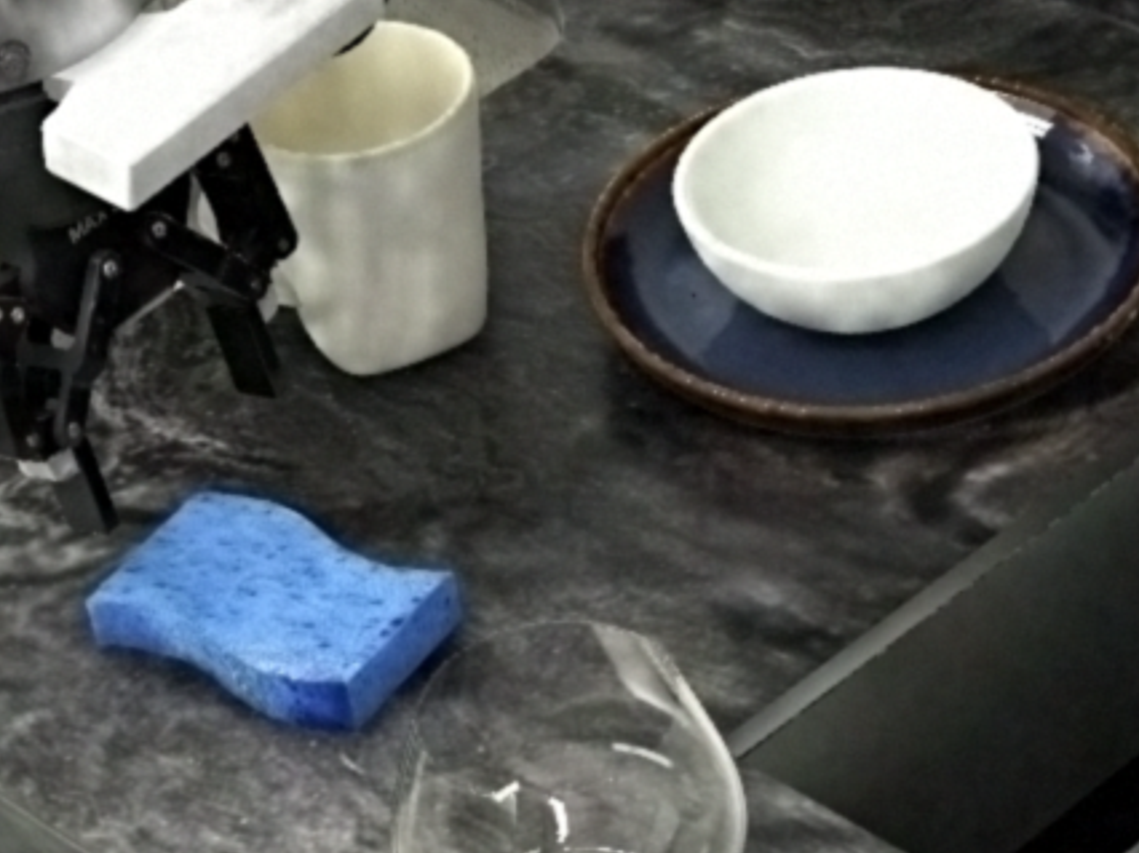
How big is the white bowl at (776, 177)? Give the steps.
Real span ~ 13.4 cm
Edge pixels: (679, 216), (1037, 184)
Apparent span = sqrt((1037 - 679)**2 + (216 - 184)**2) = 359 px
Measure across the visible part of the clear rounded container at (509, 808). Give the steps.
Real span ~ 11.5 cm
Edge pixels: (401, 764), (745, 850)
Apparent span = sqrt((745 - 401)**2 + (850 - 764)**2) = 355 px
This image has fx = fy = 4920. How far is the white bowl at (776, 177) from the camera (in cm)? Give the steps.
Depth = focal length * real span / apparent span = 4920 * 13.4 / 359 = 183.6 cm
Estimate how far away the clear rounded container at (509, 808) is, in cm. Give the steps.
Depth = focal length * real span / apparent span = 4920 * 11.5 / 355 = 159.4 cm
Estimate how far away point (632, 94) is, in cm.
202.6
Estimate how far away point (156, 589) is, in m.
1.77
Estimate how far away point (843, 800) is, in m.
1.78
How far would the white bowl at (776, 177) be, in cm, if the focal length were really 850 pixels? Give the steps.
Depth = focal length * real span / apparent span = 850 * 13.4 / 359 = 31.7 cm
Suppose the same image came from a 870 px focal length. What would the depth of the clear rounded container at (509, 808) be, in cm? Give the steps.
Depth = focal length * real span / apparent span = 870 * 11.5 / 355 = 28.2 cm
